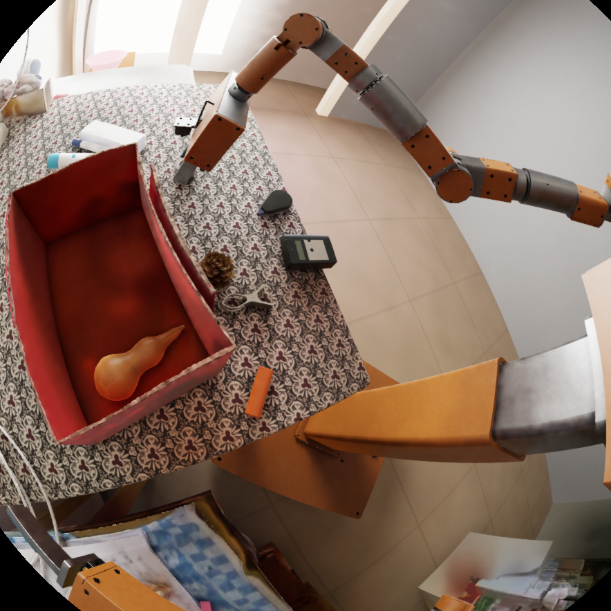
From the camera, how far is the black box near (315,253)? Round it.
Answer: 0.43 meters
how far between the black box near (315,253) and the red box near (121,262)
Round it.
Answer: 0.30 meters
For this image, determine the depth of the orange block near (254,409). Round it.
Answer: 0.32 meters
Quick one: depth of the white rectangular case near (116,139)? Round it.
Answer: 0.34 meters
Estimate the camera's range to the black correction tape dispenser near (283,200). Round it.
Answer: 0.46 meters
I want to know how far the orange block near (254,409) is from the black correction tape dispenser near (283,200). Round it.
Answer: 0.34 meters
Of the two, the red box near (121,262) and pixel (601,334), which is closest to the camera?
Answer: Pixel (601,334)
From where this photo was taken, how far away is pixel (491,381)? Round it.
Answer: 0.32 meters
